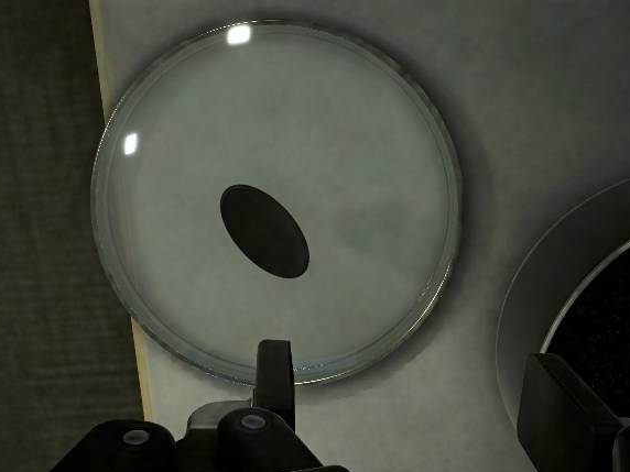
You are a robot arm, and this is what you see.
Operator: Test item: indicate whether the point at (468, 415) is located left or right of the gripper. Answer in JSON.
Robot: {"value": "right"}
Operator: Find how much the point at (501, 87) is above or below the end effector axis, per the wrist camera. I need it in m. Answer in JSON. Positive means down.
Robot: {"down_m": -0.05}
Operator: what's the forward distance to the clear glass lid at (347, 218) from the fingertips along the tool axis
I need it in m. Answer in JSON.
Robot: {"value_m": 0.27}
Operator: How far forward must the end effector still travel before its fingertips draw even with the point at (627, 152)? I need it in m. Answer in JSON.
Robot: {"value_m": 0.29}
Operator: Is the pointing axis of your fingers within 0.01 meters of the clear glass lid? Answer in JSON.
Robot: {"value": false}
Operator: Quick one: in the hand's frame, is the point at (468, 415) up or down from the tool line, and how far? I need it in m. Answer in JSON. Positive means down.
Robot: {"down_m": 0.16}
